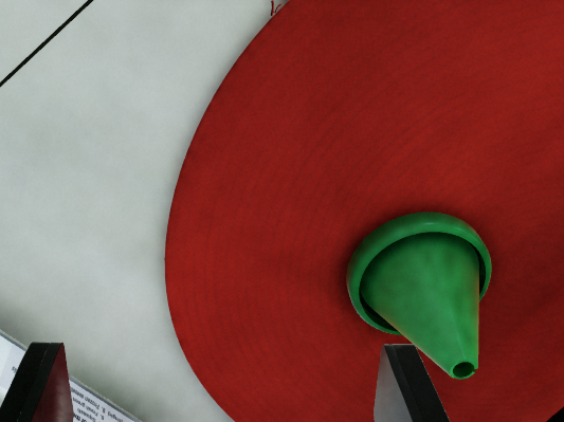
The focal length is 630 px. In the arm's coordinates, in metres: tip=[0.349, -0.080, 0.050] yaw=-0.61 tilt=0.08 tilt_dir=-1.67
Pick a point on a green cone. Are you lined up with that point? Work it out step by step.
Green cone: pixel (413, 269)
Spot straight below the gripper: (213, 108)
Gap right in the picture ≈ 0.089 m
Gap up in the picture ≈ -0.070 m
Picture right, in the arm's axes = (cos(yaw), sin(yaw)) = (cos(-0.61), sin(-0.61)) = (0.820, -0.573)
Picture up, in the arm's axes = (-sin(yaw), cos(yaw)) = (0.573, 0.820)
Move = gap right * picture right + gap up * picture up = 0.089 * (0.820, -0.573) + (-0.070) * (0.573, 0.820) = (0.033, -0.108) m
New position = tip + move = (0.349, -0.080) + (0.033, -0.108) = (0.382, -0.188) m
Distance to move = sqrt(0.033^2 + (-0.108)^2) = 0.113 m
Lined up (within 0.02 m)? 0.113 >= 0.02, so no
